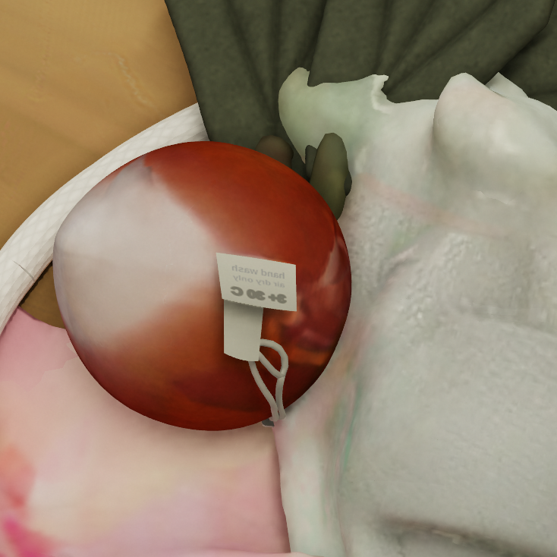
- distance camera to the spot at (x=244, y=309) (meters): 0.511
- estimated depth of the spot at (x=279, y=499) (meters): 0.564
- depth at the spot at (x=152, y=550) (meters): 0.539
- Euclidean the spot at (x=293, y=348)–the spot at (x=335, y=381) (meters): 0.021
